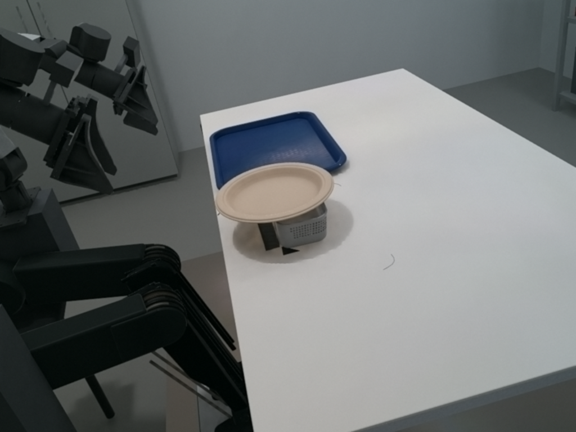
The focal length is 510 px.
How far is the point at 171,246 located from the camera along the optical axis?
7.991ft

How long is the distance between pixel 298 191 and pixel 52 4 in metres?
2.165

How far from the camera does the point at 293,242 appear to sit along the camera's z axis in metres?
0.910

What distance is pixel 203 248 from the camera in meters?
2.374

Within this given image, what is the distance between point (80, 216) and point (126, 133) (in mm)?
534

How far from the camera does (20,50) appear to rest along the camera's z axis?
25.88 inches

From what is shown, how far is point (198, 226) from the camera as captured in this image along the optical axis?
8.373 ft

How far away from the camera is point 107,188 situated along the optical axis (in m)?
0.752

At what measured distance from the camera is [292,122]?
145.5 centimetres

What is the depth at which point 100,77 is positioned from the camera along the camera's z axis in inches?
41.79

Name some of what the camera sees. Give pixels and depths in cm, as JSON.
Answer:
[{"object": "beige plate", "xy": [265, 192], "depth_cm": 99.4}]

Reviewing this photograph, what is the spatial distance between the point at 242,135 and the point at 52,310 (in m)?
0.678

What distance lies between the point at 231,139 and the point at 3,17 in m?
1.791

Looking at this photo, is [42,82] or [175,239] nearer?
[175,239]

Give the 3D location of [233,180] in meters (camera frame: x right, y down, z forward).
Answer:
(-0.108, -0.071, 1.019)

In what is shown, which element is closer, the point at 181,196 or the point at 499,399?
the point at 499,399

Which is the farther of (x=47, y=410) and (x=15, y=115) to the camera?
(x=47, y=410)

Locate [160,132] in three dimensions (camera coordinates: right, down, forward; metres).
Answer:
(-0.727, -0.475, 2.907)
